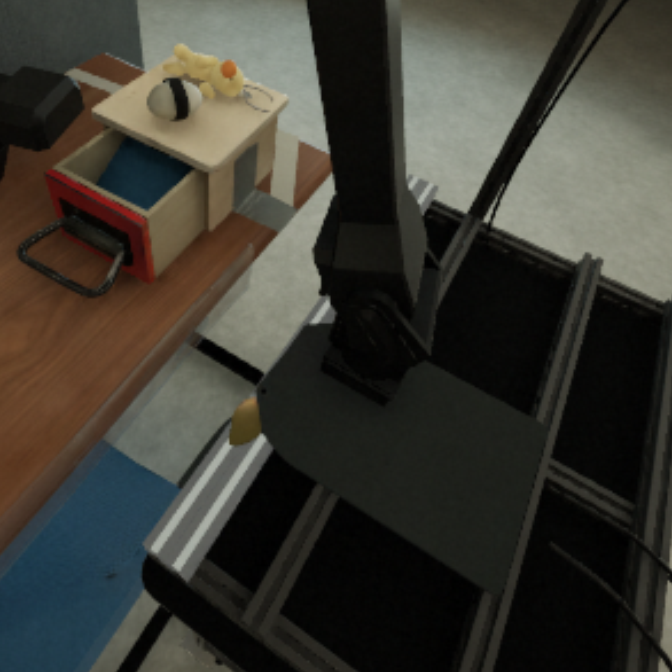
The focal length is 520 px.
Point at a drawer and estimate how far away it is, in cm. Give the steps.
Position in the image: (79, 196)
Endpoints: (48, 188), (180, 251)
Size in the image = sqrt((180 - 48)^2 + (251 - 188)^2) = 146 px
Actual size: about 13.8 cm
Distance = focal length * actual size / size in the image = 520 * 13.8 / 146 = 49.2 cm
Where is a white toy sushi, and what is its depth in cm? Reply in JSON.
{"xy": [163, 104], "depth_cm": 49.4}
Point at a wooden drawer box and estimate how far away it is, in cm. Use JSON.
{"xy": [207, 138], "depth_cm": 51.2}
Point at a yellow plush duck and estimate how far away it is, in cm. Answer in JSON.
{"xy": [207, 67], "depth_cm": 55.4}
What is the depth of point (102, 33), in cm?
77.8
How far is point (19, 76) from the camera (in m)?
0.359
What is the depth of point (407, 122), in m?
1.902
